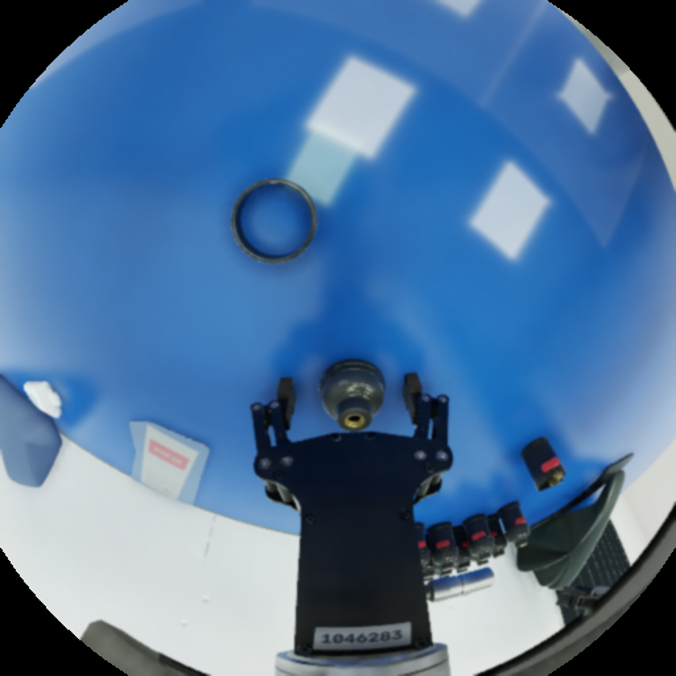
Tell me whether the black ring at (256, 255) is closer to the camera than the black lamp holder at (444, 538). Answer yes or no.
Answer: yes
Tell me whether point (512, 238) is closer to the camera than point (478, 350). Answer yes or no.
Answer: yes
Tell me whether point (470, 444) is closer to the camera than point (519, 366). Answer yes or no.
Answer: no
